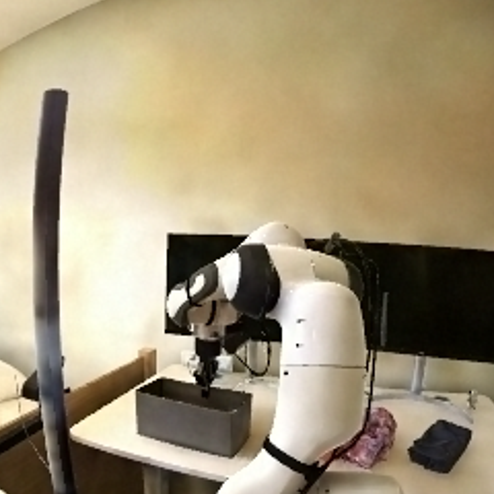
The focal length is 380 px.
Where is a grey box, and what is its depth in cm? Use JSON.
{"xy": [221, 418], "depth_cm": 89.7}
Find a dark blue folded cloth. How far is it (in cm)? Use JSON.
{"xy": [439, 437], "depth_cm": 90.5}
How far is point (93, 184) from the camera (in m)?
1.732
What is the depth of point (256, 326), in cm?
133.1
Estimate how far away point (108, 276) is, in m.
1.765
